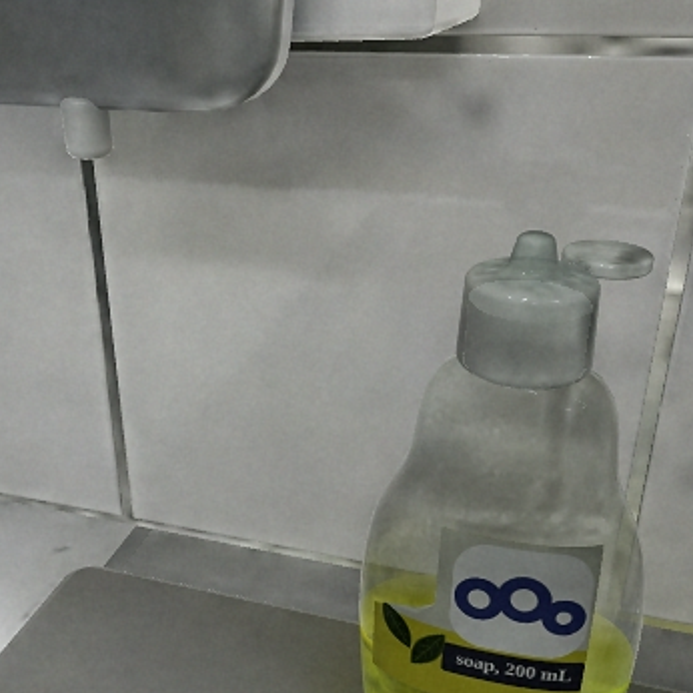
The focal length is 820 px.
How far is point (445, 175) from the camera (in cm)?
26.1
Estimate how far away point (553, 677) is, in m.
0.213
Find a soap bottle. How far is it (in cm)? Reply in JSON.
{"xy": [451, 555], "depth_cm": 20.8}
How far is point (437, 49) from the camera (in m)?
0.247
